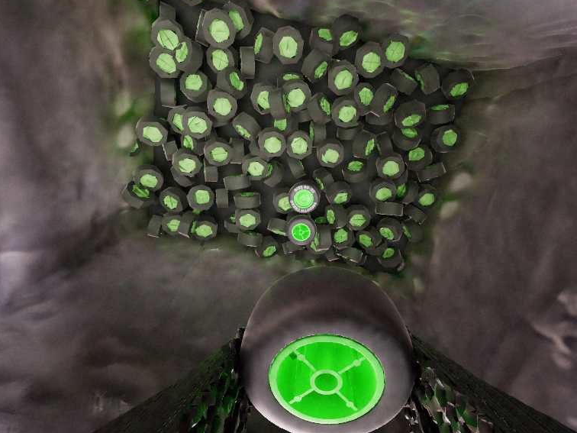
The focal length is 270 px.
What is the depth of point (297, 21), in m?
0.446
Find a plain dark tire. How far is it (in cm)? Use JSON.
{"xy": [351, 316], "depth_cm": 6.6}
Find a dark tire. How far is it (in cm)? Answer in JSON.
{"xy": [301, 218], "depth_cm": 43.9}
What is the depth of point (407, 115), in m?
0.431
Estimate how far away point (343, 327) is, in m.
0.067
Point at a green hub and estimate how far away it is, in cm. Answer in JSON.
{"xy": [301, 378], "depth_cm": 8.0}
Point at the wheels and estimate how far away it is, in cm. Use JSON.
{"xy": [224, 56], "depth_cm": 42.3}
